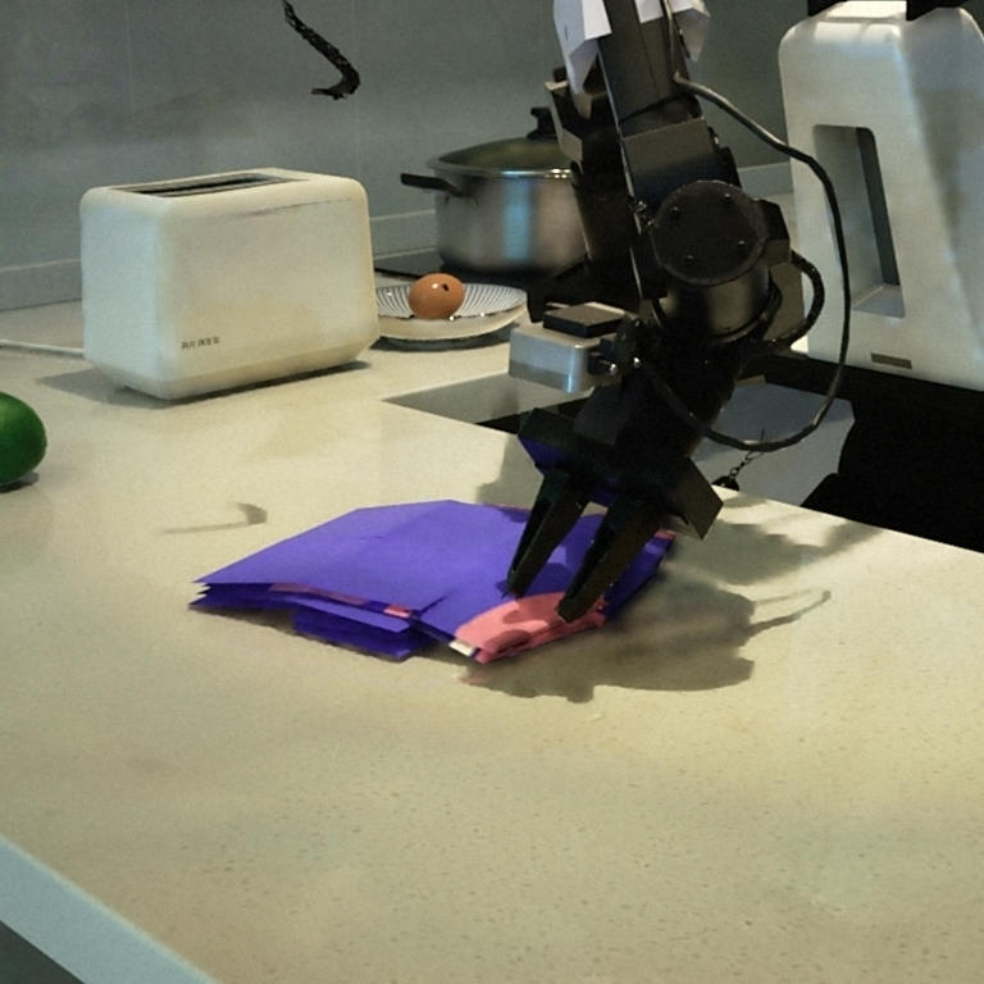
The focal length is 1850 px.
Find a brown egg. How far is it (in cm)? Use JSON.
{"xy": [434, 287], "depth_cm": 172.1}
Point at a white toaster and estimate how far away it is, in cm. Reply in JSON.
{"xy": [296, 237], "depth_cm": 151.8}
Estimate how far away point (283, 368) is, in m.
1.547
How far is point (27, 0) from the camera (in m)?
1.861
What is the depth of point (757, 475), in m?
1.878
